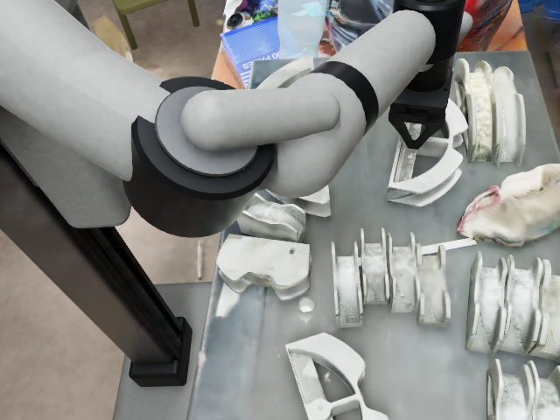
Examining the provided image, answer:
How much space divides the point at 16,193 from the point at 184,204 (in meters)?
0.532

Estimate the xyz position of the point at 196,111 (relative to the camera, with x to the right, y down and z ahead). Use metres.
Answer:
(-0.046, -0.054, 0.286)

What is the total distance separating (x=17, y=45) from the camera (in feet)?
0.957

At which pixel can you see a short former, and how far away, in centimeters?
[343,297], 58.6 centimeters

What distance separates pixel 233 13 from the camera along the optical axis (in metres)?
1.147

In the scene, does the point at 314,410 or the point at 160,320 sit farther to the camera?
the point at 160,320

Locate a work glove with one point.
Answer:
[509,210]

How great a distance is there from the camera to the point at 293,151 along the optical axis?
33.5cm

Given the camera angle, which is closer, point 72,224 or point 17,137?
point 17,137

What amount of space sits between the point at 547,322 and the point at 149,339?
2.835 ft

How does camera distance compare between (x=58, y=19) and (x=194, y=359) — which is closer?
(x=58, y=19)

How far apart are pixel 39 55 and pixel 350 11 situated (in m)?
0.862

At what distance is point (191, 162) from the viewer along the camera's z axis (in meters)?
0.294

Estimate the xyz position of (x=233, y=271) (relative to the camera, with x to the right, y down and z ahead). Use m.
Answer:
(-0.056, 0.074, 0.628)

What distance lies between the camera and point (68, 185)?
659mm

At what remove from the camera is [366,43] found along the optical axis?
407mm

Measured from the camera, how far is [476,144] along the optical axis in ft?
2.339

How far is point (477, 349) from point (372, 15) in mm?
762

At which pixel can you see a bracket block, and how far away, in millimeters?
(281, 272), 620 millimeters

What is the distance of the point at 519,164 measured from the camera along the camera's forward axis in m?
0.707
